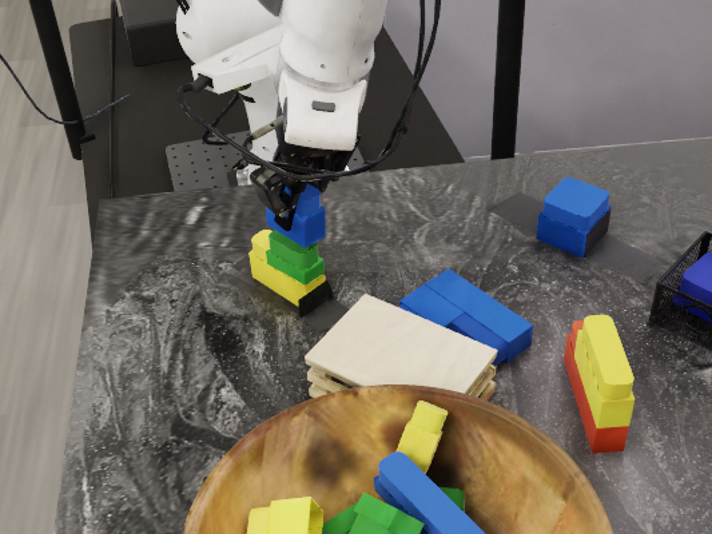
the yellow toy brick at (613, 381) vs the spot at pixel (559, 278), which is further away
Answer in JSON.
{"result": "spot at pixel (559, 278)"}
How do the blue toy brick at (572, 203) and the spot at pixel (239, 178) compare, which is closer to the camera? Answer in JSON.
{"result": "blue toy brick at (572, 203)"}
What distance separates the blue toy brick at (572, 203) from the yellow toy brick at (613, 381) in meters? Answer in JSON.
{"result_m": 0.31}
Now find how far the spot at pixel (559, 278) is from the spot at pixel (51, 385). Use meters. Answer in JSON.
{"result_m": 1.58}
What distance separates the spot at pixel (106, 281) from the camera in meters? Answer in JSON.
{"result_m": 1.22}
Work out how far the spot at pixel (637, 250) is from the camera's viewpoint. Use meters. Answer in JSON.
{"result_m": 1.22}
